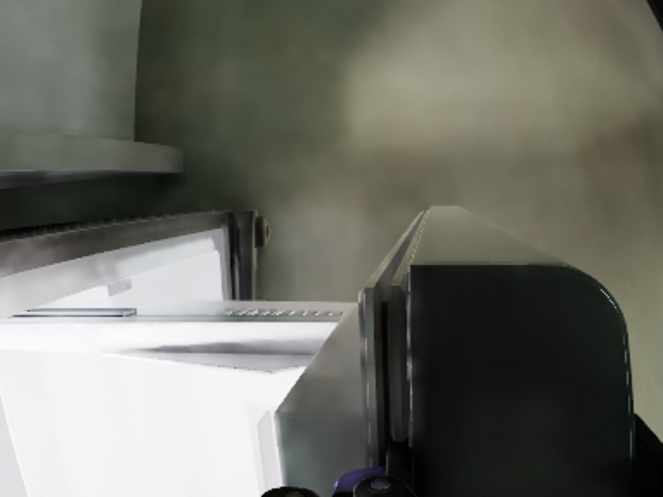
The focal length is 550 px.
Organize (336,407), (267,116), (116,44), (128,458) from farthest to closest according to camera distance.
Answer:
1. (267,116)
2. (116,44)
3. (128,458)
4. (336,407)

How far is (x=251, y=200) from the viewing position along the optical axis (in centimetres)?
89.2

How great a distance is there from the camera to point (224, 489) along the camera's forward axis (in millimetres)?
747

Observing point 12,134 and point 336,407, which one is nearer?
point 336,407

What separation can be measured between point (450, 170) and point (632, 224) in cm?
30.2

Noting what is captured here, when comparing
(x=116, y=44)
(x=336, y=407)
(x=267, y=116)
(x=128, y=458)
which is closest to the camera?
(x=336, y=407)

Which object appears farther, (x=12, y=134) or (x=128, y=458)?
(x=128, y=458)

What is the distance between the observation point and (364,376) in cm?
13.7

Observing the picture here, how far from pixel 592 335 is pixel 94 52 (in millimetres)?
766

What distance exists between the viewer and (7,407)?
0.52m

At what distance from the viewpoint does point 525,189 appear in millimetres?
808

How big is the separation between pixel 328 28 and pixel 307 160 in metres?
0.21

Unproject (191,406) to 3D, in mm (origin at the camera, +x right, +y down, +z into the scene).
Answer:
(-202, 214, 739)

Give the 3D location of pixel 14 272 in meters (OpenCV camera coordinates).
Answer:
(-0.247, 0.011, 0.383)

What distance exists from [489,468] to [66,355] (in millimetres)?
615

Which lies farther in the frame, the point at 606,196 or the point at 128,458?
the point at 606,196

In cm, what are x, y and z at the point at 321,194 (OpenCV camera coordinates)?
(-1.7, -8.4, 86.9)

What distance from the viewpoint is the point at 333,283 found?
34.66 inches

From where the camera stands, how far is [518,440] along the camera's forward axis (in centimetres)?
12.4

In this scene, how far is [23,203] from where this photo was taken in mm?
982

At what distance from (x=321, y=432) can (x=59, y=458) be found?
1.846 feet

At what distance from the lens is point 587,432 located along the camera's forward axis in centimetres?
12.1

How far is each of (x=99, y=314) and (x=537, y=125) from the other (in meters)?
0.66
